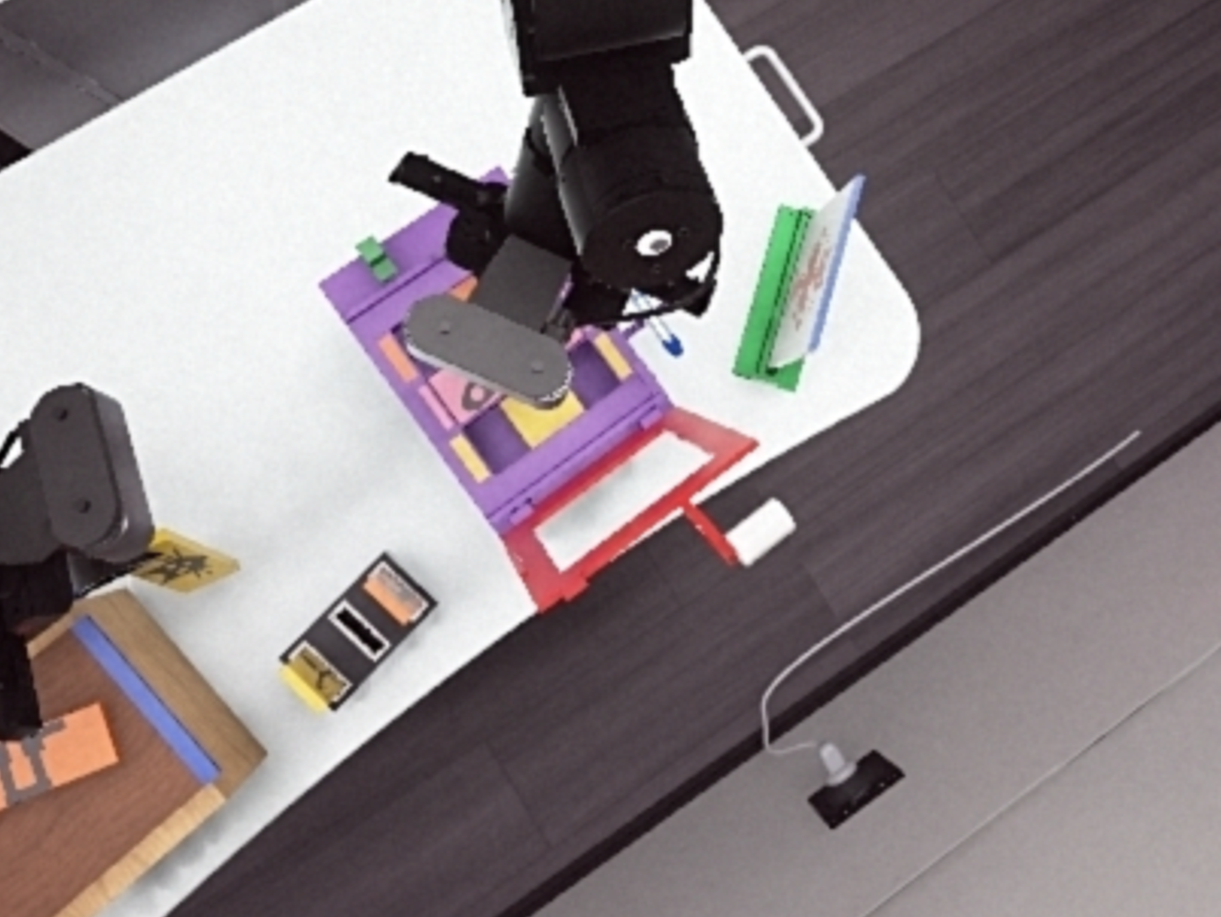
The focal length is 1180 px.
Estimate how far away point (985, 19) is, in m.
1.674
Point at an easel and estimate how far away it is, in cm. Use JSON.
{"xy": [788, 381], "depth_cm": 86.4}
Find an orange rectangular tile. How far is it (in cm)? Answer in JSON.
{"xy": [65, 751], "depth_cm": 64.2}
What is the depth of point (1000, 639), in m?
1.312
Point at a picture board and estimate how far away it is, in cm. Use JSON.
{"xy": [806, 338], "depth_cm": 75.1}
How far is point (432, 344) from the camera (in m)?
0.530
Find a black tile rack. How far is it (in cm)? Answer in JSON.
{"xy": [356, 639], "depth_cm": 76.7}
